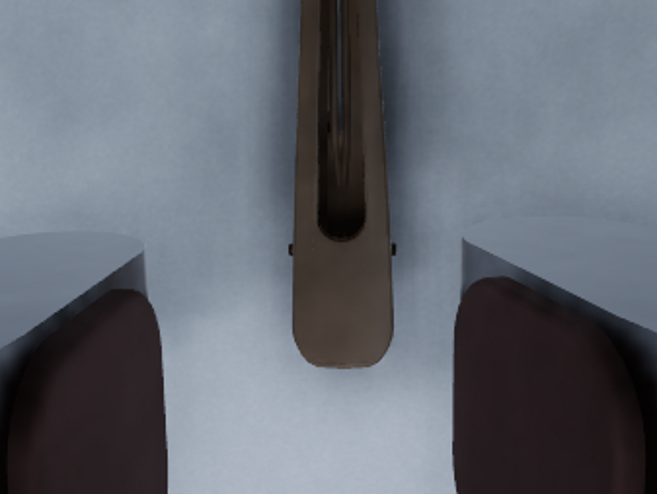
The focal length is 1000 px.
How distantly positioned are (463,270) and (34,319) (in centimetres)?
4.8

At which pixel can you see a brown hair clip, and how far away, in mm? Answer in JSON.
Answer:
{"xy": [347, 209], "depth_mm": 137}

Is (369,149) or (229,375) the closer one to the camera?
(369,149)

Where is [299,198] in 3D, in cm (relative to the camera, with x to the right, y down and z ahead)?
(-0.4, -0.6, 13.1)

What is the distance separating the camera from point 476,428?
102 mm

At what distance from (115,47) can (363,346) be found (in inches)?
2.13

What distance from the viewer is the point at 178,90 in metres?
0.140

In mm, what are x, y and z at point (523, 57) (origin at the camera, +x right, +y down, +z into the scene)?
(26, -26, 138)

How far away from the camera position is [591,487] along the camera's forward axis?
0.081 meters

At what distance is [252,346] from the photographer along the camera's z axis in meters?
0.149

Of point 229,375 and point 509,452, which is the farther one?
point 229,375

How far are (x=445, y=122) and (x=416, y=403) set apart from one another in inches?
1.65

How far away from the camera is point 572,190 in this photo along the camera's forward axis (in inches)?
5.58

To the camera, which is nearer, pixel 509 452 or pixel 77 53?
pixel 509 452

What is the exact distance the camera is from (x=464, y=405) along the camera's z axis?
0.341ft

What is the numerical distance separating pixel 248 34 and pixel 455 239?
0.135 feet

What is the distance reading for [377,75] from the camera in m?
0.128

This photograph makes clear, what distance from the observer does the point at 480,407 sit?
0.329 feet
